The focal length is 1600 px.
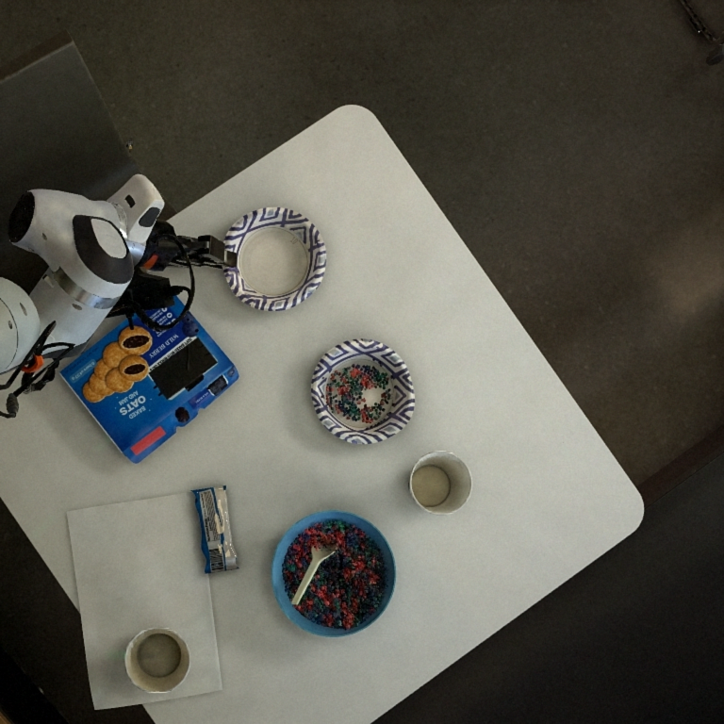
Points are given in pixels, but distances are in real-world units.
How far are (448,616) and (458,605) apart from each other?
0.021 m

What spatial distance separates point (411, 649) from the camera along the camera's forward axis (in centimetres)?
229.0

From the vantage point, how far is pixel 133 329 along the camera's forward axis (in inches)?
84.79

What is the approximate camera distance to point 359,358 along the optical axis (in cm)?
232.6

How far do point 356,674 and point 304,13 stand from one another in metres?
1.452

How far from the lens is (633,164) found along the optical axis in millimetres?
3200

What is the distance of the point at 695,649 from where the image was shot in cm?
258.2

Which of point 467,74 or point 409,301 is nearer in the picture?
point 409,301

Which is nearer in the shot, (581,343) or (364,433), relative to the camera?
(364,433)

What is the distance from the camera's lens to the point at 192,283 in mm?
2063

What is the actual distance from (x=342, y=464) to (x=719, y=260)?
1206mm

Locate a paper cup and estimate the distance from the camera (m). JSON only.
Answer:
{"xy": [437, 486], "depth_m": 2.312}

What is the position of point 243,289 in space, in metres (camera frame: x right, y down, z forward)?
(-0.170, -0.104, 2.292)

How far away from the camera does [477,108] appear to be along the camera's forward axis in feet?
10.442

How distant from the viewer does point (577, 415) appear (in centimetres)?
235.4

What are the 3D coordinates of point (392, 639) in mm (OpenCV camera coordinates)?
(44, 398, 2289)

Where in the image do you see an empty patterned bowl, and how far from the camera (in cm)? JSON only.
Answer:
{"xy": [282, 256], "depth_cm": 233.5}

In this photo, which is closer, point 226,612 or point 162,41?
point 226,612

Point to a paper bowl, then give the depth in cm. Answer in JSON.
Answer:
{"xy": [360, 353], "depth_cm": 231.2}

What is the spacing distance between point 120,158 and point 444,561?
0.862 metres
